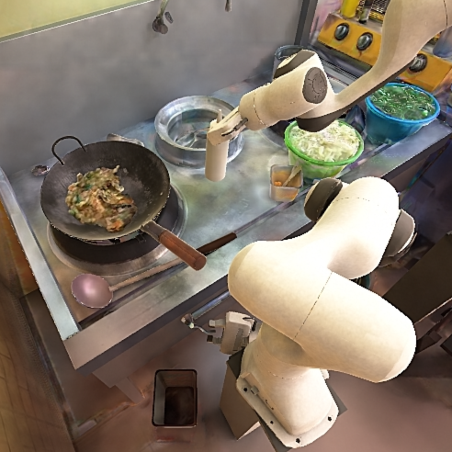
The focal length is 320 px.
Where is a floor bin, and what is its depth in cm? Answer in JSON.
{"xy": [181, 412], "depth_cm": 132.3}
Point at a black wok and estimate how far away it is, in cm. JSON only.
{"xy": [152, 172], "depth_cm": 99.1}
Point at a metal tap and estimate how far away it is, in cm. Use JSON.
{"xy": [158, 23], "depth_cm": 103.5}
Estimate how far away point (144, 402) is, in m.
1.348
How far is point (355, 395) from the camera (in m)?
1.347
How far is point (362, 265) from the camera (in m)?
0.487
